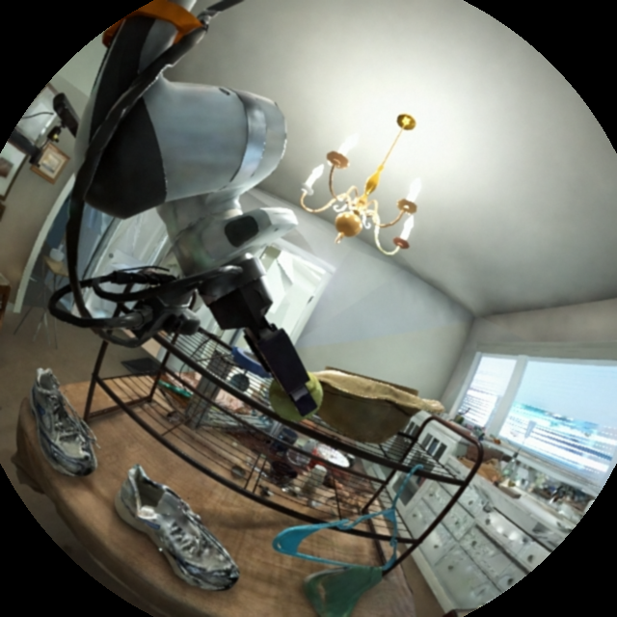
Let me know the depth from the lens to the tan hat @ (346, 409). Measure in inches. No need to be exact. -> ~15 inches
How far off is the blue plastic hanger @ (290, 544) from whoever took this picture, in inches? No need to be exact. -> ~7 inches
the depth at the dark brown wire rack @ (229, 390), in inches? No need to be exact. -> ~14 inches
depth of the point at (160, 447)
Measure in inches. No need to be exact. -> ~18 inches
